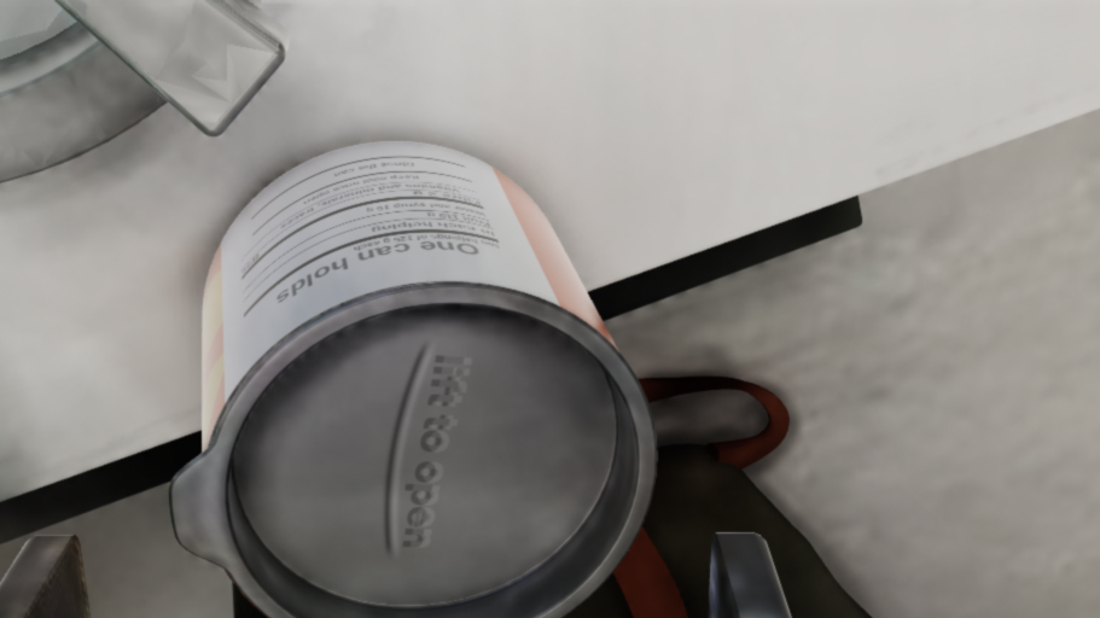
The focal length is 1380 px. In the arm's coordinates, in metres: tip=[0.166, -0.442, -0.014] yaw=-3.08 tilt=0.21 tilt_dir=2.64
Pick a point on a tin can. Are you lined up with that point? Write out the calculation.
Tin can: pixel (251, 292)
Spot straight below the gripper: (404, 516)
Gap right in the picture ≈ -0.019 m
Gap up in the picture ≈ 0.033 m
Picture right, in the arm's axes = (cos(yaw), sin(yaw)) = (cos(-3.08), sin(-3.08)) = (-0.998, -0.062)
Picture up, in the arm's axes = (-sin(yaw), cos(yaw)) = (0.062, -0.998)
Move = gap right × picture right + gap up × picture up = -0.019 × (-0.998, -0.062) + 0.033 × (0.062, -0.998) = (0.021, -0.032) m
New position = tip + move = (0.166, -0.442) + (0.021, -0.032) = (0.187, -0.474) m
Length of the move = √(0.021² + (-0.032)²) = 0.038 m
Lined up (within 0.02 m)? 0.038 ≥ 0.02, so no
